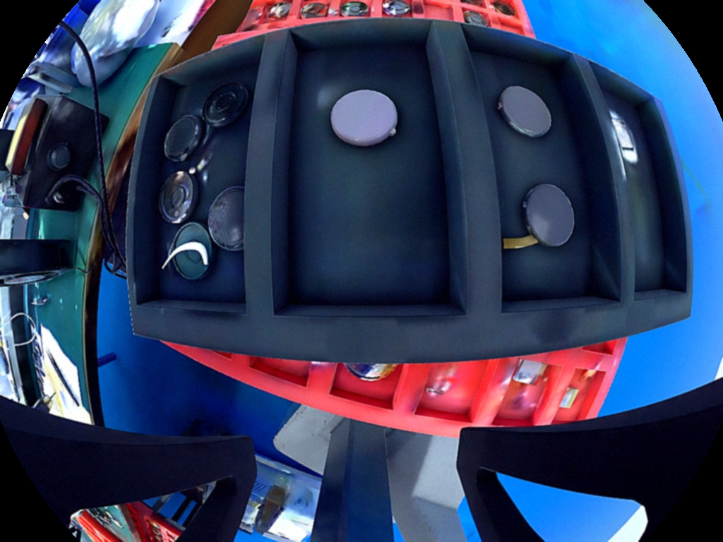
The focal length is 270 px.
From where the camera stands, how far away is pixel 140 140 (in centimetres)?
15.9

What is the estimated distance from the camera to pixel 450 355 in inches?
5.57

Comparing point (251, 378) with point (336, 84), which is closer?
point (336, 84)

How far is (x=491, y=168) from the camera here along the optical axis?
0.445 ft

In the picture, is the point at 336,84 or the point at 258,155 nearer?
the point at 258,155

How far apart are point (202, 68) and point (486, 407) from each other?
15.27 inches

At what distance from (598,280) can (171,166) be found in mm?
374

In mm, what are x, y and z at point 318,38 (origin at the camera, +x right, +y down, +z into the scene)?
(-35, -187, 158)

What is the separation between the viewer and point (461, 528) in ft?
1.36

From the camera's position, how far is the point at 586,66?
124 mm

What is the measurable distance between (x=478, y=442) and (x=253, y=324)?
0.14m

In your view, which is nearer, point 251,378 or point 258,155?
point 258,155

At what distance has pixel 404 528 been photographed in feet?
1.40

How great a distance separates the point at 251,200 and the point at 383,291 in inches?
4.02

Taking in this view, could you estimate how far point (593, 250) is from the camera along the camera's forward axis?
15.9cm

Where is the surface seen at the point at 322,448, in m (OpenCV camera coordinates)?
(-0.124, 0.564, 0.722)

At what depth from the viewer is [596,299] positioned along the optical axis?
5.79 inches
